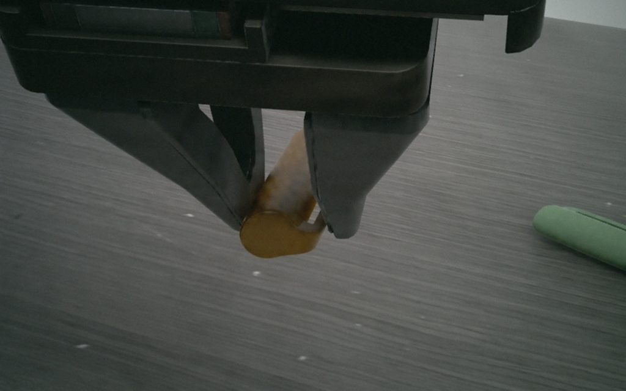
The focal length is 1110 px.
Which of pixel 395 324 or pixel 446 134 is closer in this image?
pixel 395 324

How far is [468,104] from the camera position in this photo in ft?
1.866

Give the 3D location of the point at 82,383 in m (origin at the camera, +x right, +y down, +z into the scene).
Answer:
(-0.068, 0.055, 0.326)

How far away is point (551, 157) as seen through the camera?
0.504 metres

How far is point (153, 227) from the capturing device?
0.426 meters

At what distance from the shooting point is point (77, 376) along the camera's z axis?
330 millimetres

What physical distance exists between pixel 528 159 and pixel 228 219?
0.278m

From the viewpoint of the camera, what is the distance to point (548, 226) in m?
0.415

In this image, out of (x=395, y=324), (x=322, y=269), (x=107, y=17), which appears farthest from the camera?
(x=322, y=269)

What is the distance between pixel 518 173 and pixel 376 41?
12.59 inches

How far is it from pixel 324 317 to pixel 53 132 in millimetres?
209

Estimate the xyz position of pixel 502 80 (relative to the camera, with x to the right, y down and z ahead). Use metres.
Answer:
(0.104, -0.063, 0.608)

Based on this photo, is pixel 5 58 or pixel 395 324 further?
pixel 5 58

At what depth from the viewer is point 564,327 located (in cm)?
36.4

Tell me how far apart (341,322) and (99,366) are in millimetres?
80

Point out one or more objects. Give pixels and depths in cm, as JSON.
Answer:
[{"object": "green pen cap", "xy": [604, 242], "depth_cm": 39.9}]

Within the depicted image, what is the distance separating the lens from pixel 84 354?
1.119 feet

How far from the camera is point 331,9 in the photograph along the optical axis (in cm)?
17.3
